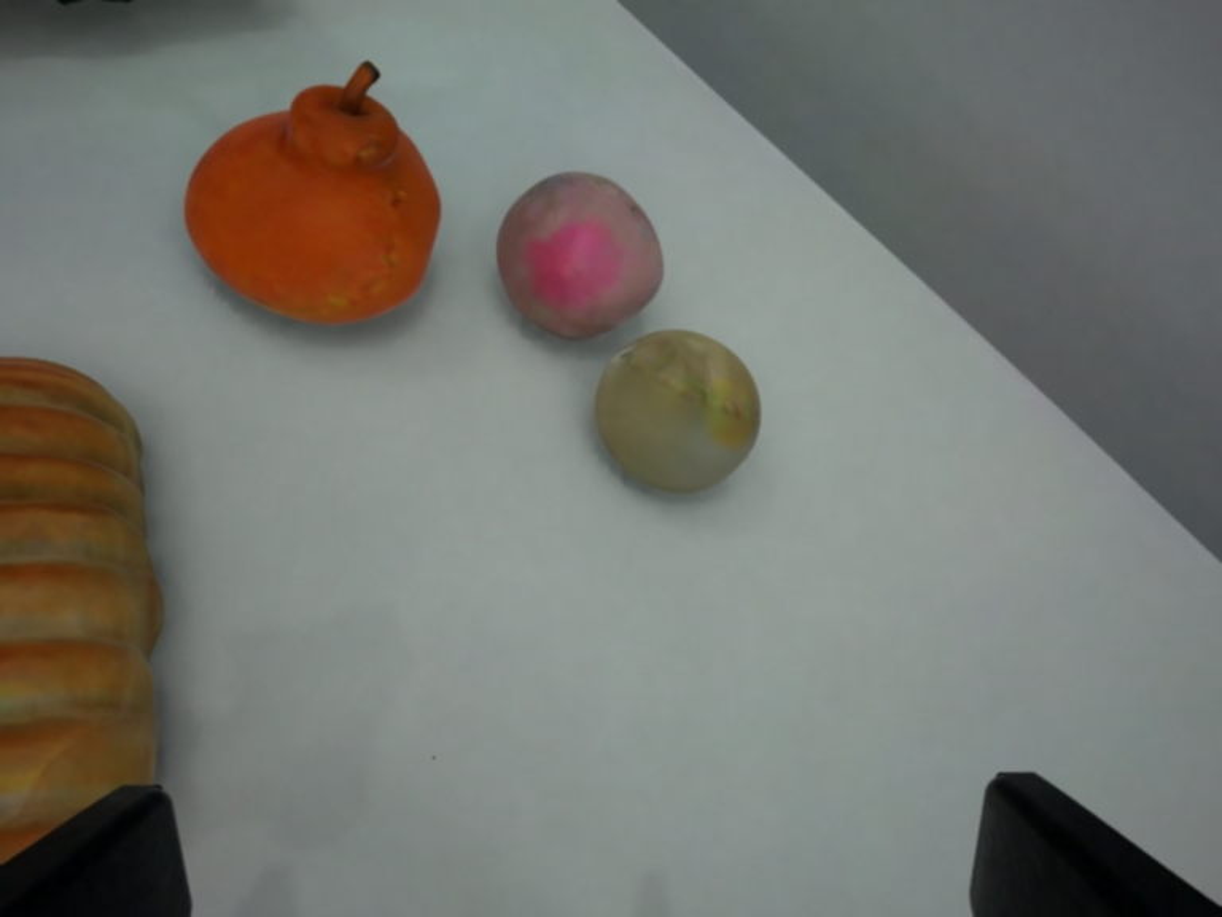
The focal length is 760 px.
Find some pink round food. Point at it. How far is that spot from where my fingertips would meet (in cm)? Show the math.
Where the fingertips would meet: pixel (581, 843), depth ≈ 9.5 cm
Pink round food: pixel (597, 279), depth ≈ 30.2 cm
Ahead = object depth - fingertip depth = 30.2 - 9.5 = 20.7 cm
Right of the fingertips ≈ -0.2 cm
Down from the fingertips ≈ -11.9 cm
Straight-line distance = √(ahead² + right² + down²) = √(20.7² + (-0.2)² + (-11.9)²) = 23.9 cm
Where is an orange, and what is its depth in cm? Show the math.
Position in the image: (354, 236)
Edge pixels: (210, 270), (424, 161)
Apparent size = √((424 - 210)² + (270 - 161)²) = 240 px
True size ≈ 8.7 cm
Distance = focal length × true size / apparent size = 760 × 8.7 / 240 = 27.5 cm
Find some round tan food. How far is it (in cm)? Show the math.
Position in the image: (675, 382)
Edge pixels: (618, 351), (736, 469)
Apparent size = √((736 - 618)² + (469 - 351)²) = 167 px
True size ≈ 6.7 cm
Distance = focal length × true size / apparent size = 760 × 6.7 / 167 = 30.5 cm
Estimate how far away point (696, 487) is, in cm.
30.8
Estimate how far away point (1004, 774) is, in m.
0.093
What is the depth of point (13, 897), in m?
0.072
